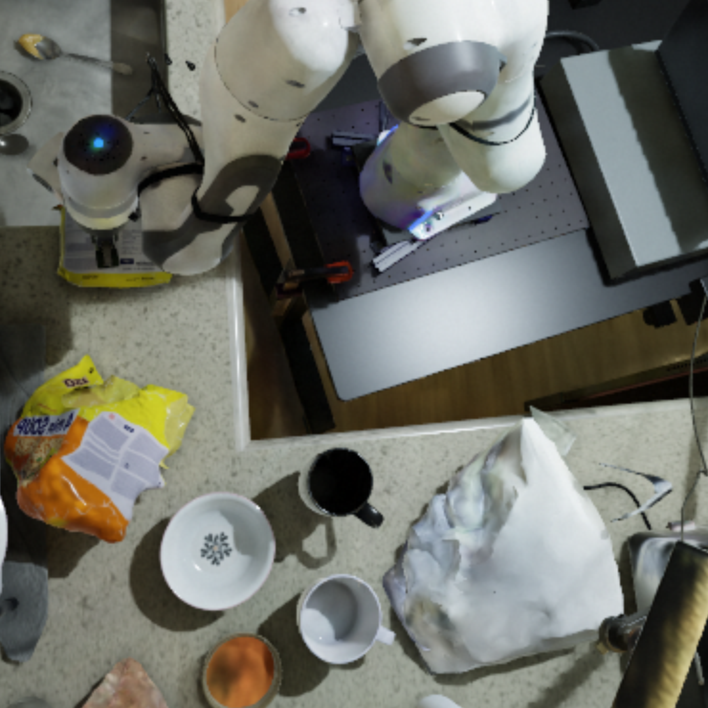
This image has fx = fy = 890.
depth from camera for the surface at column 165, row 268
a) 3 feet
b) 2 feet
a
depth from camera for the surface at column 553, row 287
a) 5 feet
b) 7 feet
a
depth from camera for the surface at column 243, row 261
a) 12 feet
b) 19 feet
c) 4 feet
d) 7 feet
d
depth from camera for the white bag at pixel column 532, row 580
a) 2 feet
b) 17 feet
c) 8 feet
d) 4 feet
d
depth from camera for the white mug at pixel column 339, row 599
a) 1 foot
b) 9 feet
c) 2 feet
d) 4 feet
d
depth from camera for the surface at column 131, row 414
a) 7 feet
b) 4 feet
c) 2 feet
b
